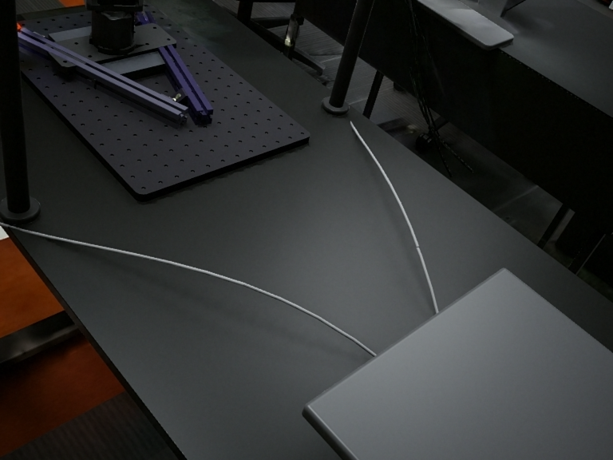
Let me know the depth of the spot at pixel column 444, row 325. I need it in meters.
About 0.66 m.
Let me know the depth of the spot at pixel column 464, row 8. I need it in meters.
About 1.52 m.
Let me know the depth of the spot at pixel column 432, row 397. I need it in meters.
About 0.59 m.
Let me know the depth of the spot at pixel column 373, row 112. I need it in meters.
About 2.58 m.
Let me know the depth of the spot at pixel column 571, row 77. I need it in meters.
About 1.42 m.
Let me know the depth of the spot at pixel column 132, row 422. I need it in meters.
About 1.44 m.
